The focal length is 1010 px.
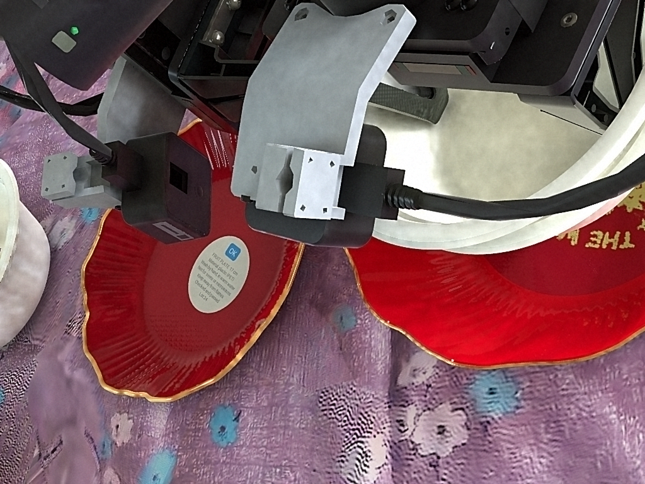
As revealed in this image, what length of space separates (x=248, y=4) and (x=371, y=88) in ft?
0.566

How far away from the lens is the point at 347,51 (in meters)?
0.318

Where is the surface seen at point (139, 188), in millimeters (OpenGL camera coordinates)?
(-81, 24, -449)

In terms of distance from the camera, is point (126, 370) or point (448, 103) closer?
point (448, 103)

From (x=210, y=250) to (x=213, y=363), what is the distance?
78mm

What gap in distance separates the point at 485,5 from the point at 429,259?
0.186 meters

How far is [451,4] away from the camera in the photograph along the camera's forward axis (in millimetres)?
310

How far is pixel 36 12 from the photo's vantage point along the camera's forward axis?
273 millimetres

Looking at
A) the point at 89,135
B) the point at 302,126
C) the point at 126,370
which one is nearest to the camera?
the point at 302,126

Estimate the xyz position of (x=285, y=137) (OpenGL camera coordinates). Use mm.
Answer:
(-12, 34, -329)

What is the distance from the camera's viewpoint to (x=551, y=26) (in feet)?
1.022

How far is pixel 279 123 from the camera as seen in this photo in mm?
331

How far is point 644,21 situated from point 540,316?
0.423ft

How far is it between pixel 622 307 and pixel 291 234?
0.155m

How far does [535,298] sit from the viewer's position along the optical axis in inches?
17.42

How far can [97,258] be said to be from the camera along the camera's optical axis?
0.626m

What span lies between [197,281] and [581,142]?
26.5cm

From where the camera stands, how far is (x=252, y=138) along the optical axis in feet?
1.116

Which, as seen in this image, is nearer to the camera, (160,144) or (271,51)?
(271,51)

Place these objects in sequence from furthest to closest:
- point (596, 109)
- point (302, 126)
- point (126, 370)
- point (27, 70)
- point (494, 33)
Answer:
point (126, 370) > point (27, 70) > point (596, 109) > point (302, 126) > point (494, 33)

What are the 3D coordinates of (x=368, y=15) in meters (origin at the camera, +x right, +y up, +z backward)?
(0.015, 0.072, -0.320)

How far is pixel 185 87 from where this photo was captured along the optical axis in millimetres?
454
